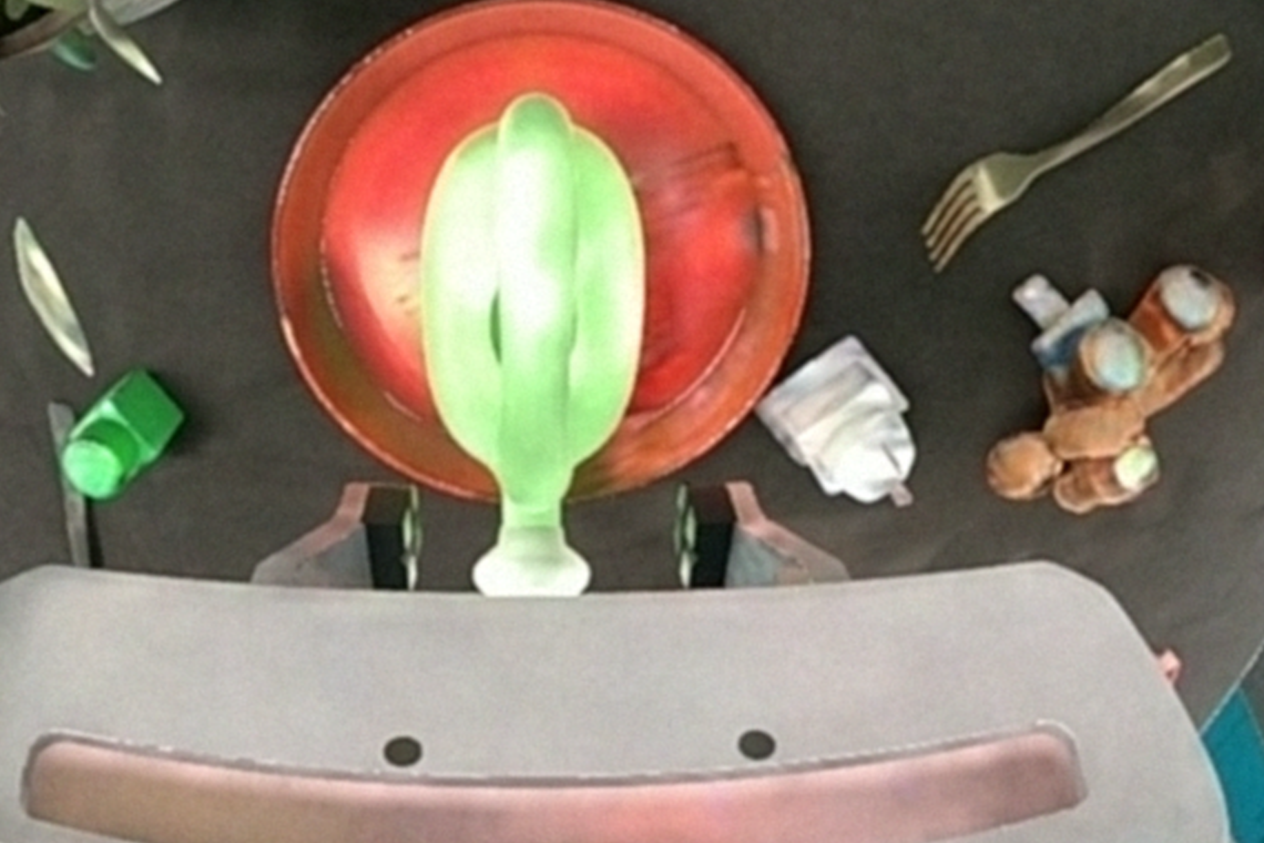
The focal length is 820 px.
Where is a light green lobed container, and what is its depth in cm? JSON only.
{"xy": [517, 196], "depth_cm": 18.5}
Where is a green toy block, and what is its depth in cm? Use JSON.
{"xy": [100, 455], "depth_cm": 28.8}
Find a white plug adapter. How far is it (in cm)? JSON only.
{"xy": [852, 427], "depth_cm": 31.2}
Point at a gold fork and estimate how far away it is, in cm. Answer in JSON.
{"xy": [1001, 187], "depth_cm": 30.2}
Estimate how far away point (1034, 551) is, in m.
0.385
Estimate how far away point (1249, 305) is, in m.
0.328
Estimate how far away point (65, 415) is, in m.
0.338
